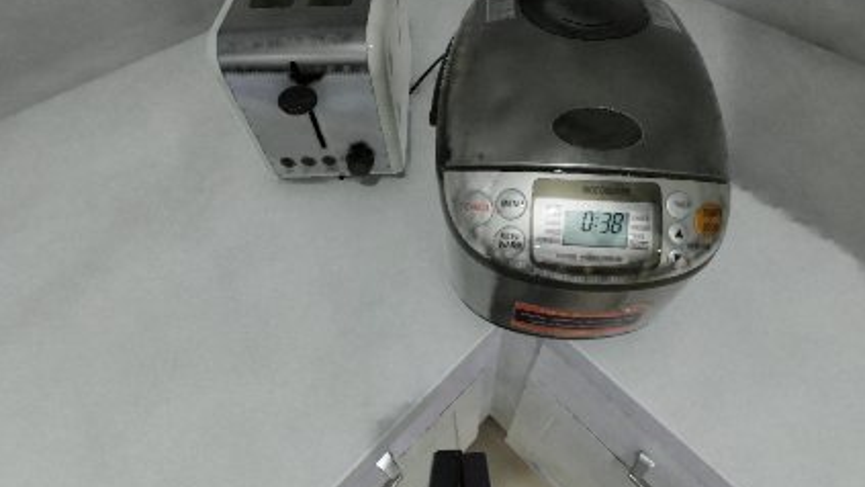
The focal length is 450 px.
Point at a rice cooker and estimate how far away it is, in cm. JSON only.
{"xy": [544, 154], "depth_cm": 29.9}
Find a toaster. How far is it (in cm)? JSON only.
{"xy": [330, 41], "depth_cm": 38.3}
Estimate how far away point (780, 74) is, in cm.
65.4
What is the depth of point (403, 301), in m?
0.44
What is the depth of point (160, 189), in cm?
52.2
